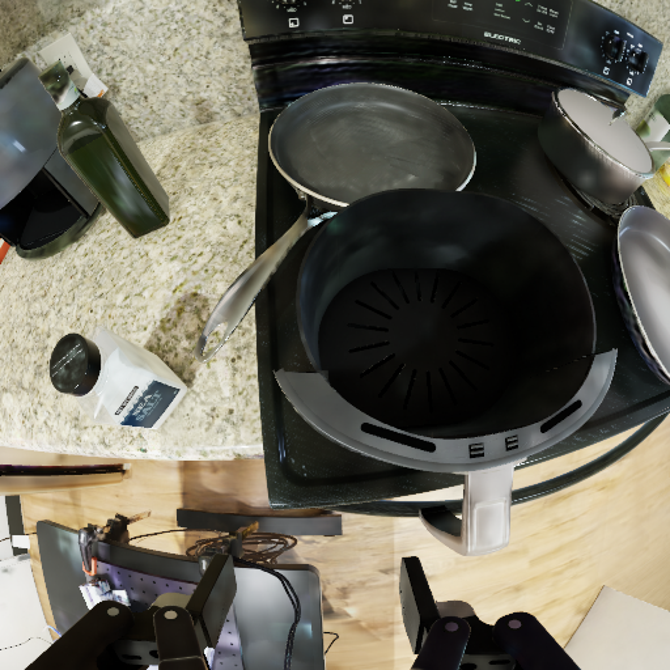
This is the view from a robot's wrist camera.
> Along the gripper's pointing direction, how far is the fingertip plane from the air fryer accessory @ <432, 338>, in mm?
194 mm
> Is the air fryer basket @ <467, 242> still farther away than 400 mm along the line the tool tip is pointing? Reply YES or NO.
NO
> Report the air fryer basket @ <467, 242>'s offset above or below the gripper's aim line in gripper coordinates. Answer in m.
0.186 m up
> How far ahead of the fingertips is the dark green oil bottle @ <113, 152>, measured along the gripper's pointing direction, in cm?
17.3 cm
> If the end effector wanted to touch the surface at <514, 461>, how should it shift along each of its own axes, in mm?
111 mm right, then 26 mm up, then 45 mm forward
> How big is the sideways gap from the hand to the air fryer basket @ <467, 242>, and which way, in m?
0.131 m right
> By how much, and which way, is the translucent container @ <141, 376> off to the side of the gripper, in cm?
17.6 cm left
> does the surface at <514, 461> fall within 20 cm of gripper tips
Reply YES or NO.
YES
